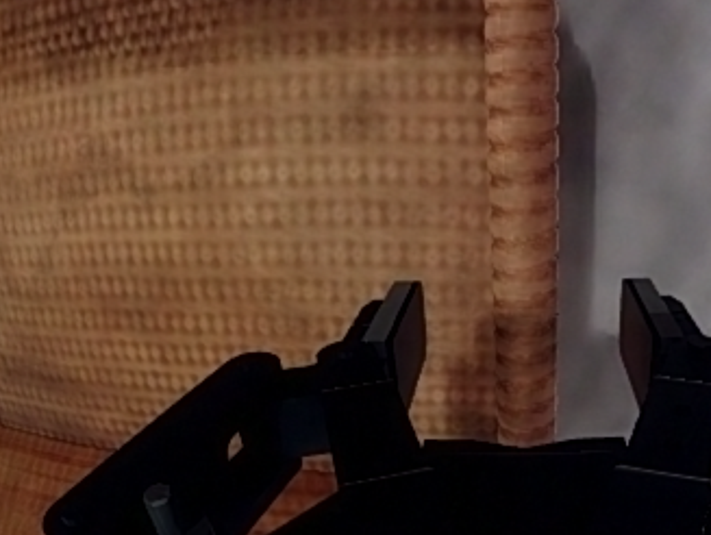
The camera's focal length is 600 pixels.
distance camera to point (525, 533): 6.8cm.
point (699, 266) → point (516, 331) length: 15.3cm.
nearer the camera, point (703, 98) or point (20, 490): Point (703, 98).
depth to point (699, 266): 23.0cm.
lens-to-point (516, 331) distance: 12.6cm.
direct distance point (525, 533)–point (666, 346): 6.1cm.
